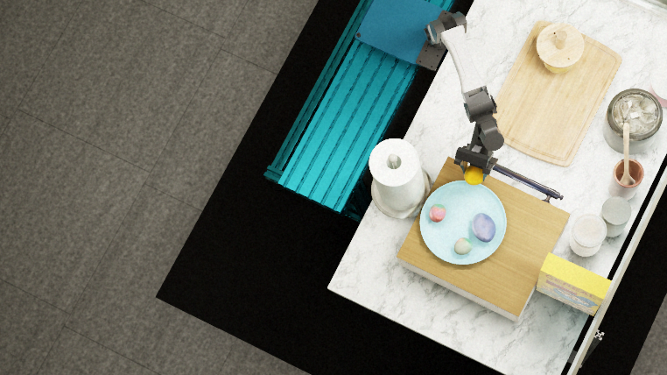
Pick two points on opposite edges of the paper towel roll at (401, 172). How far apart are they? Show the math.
Actual span ≈ 13.7 cm
Opposite edges: (374, 182), (420, 166)
Span in pixels = √((420 − 374)² + (182 − 166)²) = 49 px
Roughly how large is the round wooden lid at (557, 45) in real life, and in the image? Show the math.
Actual span ≈ 14.1 cm
Opposite edges: (536, 45), (583, 45)
Span in pixels = 583 − 536 = 47 px
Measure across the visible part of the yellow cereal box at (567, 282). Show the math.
Actual span ≈ 18.7 cm
Opposite edges: (540, 270), (603, 299)
Span in pixels = √((603 − 540)² + (299 − 270)²) = 69 px
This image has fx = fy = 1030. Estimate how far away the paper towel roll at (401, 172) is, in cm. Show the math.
Depth = focal length × actual span / span in pixels = 1030 × 13.7 / 49 = 288.0 cm
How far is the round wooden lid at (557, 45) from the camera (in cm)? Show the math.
Depth = focal length × actual span / span in pixels = 1030 × 14.1 / 47 = 309.0 cm
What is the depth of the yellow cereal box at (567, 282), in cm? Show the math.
Depth = focal length × actual span / span in pixels = 1030 × 18.7 / 69 = 279.1 cm
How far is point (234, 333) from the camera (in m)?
3.783
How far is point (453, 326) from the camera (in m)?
3.048
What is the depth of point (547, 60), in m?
3.081
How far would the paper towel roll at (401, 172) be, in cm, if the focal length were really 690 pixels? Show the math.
Depth = focal length × actual span / span in pixels = 690 × 13.7 / 49 = 192.9 cm
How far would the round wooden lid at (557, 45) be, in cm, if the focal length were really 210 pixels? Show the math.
Depth = focal length × actual span / span in pixels = 210 × 14.1 / 47 = 63.0 cm
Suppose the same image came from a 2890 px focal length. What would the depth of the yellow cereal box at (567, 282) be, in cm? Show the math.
Depth = focal length × actual span / span in pixels = 2890 × 18.7 / 69 = 783.2 cm
